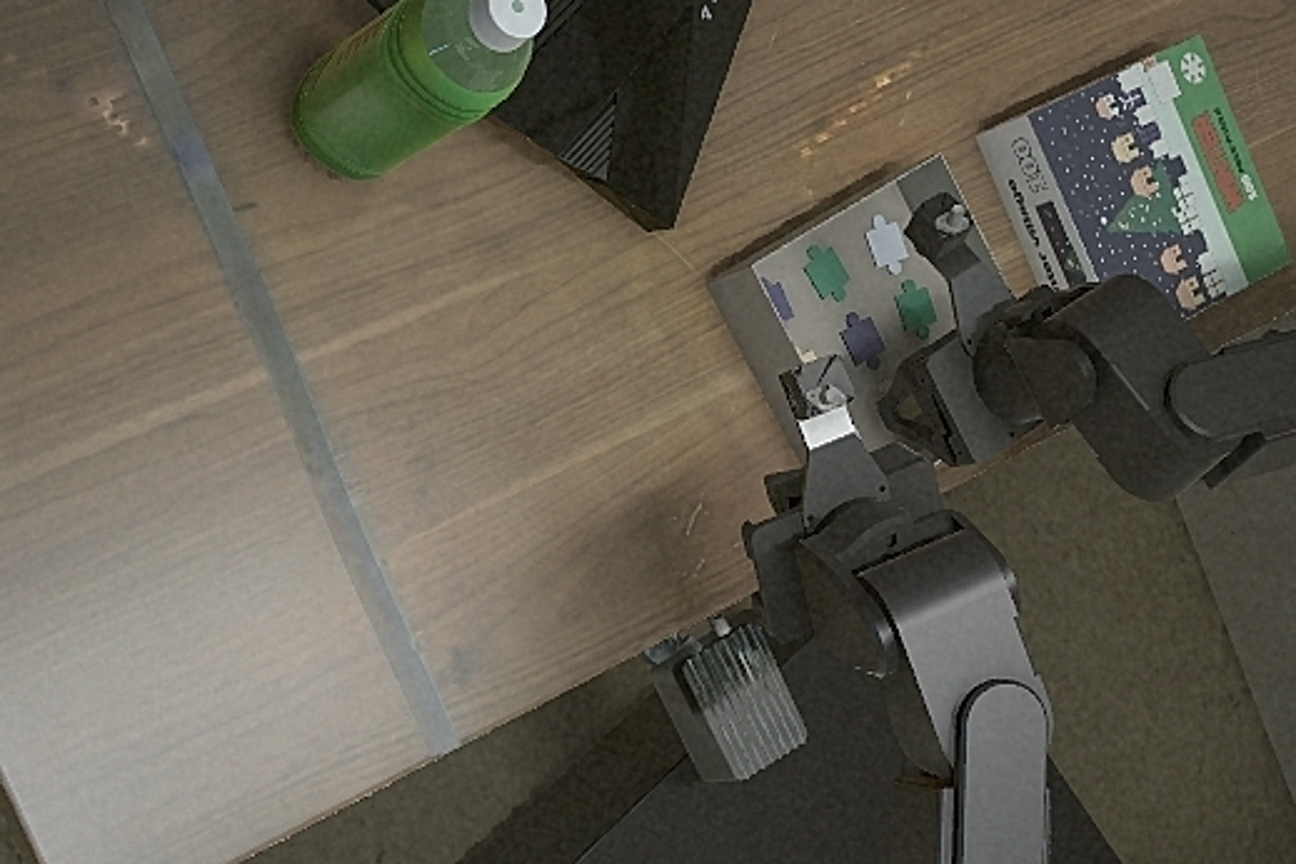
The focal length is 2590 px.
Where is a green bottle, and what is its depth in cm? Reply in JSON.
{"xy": [358, 106], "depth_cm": 128.3}
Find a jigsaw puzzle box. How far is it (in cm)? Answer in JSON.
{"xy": [1147, 151], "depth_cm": 159.2}
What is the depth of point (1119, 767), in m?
2.71
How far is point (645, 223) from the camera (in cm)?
144.9
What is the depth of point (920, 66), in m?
1.57
